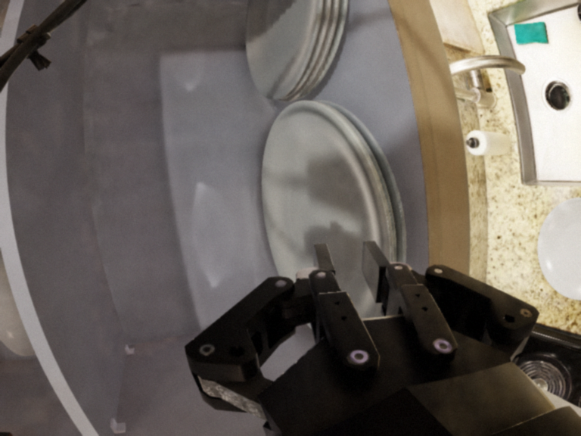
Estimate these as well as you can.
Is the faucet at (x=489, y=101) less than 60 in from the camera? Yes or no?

Yes.

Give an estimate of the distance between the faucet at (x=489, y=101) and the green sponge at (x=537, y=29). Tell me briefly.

Roughly 13.2 in in a straight line.

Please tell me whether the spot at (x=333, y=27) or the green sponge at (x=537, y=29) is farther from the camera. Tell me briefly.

That's the green sponge at (x=537, y=29).

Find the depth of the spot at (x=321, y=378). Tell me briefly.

I'd estimate 2.8 in.

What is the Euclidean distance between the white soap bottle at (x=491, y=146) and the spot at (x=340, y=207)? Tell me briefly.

It's about 21.5 in.

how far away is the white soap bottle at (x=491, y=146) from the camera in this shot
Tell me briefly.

Around 21.6 in.

